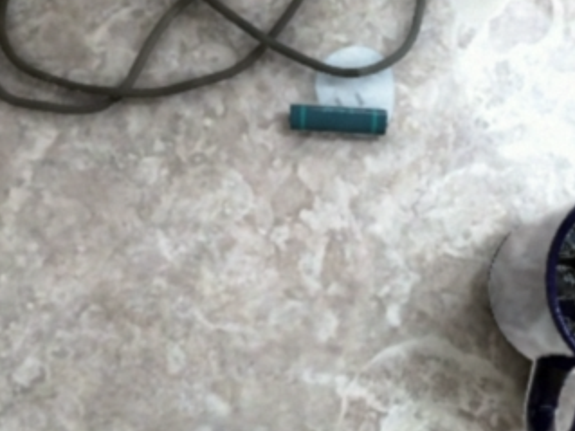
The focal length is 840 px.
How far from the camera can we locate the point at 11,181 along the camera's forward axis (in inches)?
16.62

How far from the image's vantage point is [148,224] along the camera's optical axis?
421mm

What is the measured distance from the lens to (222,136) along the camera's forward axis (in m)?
0.43

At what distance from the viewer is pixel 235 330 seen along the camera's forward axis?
1.367 ft

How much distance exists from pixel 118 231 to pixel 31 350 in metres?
0.07

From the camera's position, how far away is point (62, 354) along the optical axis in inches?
16.30

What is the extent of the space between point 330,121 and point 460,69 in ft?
0.26

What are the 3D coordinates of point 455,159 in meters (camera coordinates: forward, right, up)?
(0.428, 0.088, 0.029)

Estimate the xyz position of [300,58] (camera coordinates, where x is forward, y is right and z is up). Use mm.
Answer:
(417, 7, 79)

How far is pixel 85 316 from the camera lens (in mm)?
416

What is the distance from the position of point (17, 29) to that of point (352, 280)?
21.1 cm

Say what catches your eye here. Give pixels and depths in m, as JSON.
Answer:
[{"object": "dark teal battery", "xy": [341, 121], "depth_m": 0.415}]

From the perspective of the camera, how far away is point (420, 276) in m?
0.42

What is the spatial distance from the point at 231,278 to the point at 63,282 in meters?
0.08

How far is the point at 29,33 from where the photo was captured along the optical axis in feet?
1.41
